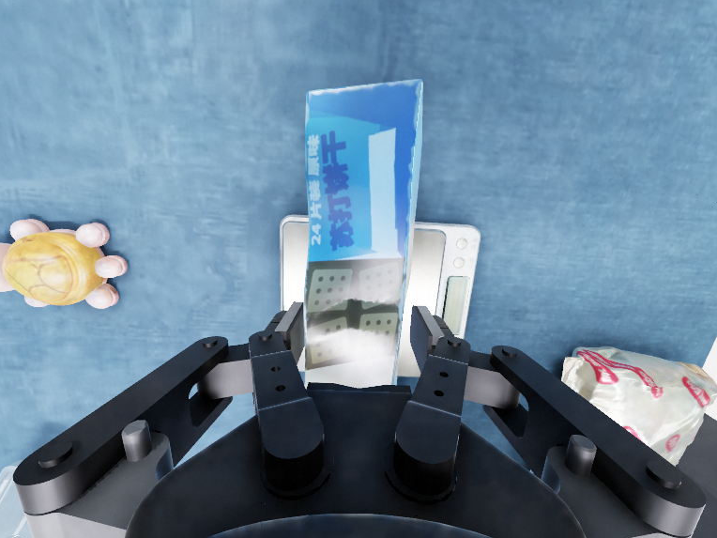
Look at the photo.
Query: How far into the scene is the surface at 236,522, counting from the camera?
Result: Looks like 50 mm.
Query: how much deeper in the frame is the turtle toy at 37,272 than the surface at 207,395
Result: Looks like 61 mm.
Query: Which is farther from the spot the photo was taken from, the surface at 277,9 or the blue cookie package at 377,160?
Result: I'd go with the surface at 277,9.
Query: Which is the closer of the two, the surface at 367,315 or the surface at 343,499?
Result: The closer one is the surface at 343,499.
